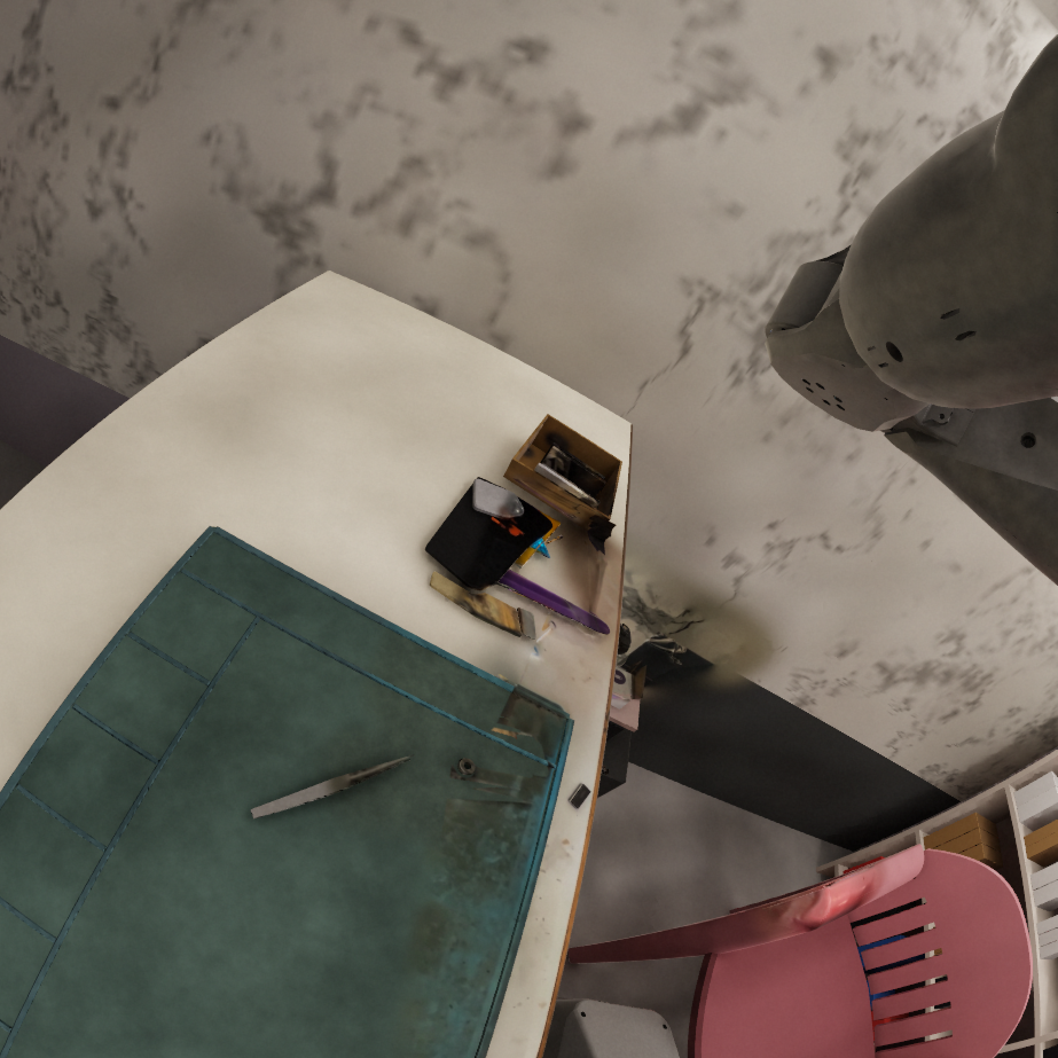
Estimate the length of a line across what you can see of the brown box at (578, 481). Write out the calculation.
Physical size ≈ 12.4 cm
Edges: (526, 440), (613, 508)
Apparent size = √((613 - 526)² + (508 - 440)²) = 110 px
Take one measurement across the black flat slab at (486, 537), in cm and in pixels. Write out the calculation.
Physical size ≈ 7.8 cm
Edges: (450, 513), (517, 558)
Apparent size = √((517 - 450)² + (558 - 513)²) = 81 px
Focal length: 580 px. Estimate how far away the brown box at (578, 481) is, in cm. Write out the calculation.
Depth = focal length × physical size / apparent size = 580 × 12.4 / 110 = 65.4 cm
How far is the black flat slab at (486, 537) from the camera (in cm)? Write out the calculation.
Depth = focal length × physical size / apparent size = 580 × 7.8 / 81 = 55.9 cm
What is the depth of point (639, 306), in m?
0.743
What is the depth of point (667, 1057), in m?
0.705
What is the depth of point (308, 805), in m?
0.345
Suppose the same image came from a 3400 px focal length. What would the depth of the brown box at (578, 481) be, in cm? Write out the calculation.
Depth = focal length × physical size / apparent size = 3400 × 12.4 / 110 = 383.3 cm
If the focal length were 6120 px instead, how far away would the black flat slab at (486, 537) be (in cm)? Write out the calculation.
Depth = focal length × physical size / apparent size = 6120 × 7.8 / 81 = 589.3 cm
